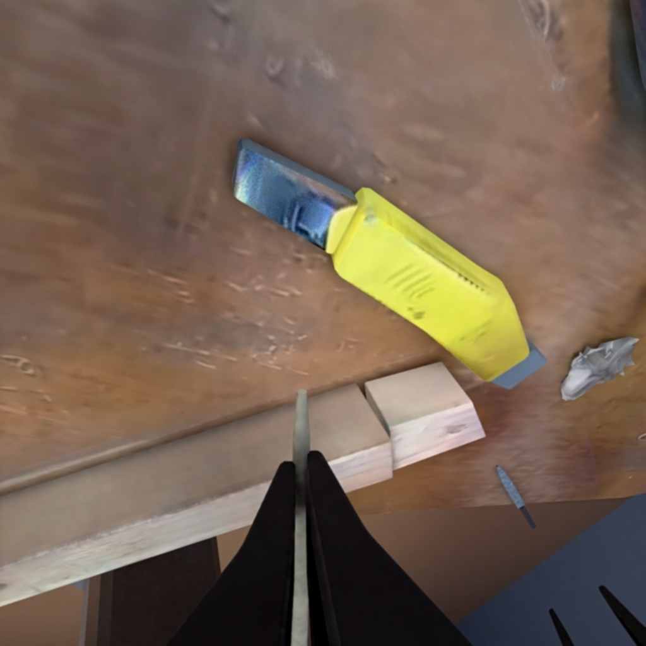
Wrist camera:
Please tell me the depth of the small blue-grey hand file at (x=513, y=491) as seen from the camera. Use mm. Digits only. 346
How far away does the yellow utility knife at (x=354, y=245) sit from the point where this was shot in mm? Digits only. 152
How far does the camera sit from the spot at pixel (x=397, y=456) in mm? Digits only. 212
Depth of the spot at pixel (x=135, y=521) minus depth of the spot at pixel (x=644, y=72) in mm? Digits only. 31
Give me the range from the camera to the spot at pixel (x=160, y=502). Use mm. Digits only. 183
How much distance separates the camera from the spot at pixel (x=459, y=335) in mm? Digits only. 196
please estimate depth for the spot at pixel (x=3, y=542)
Use mm. Digits only. 179
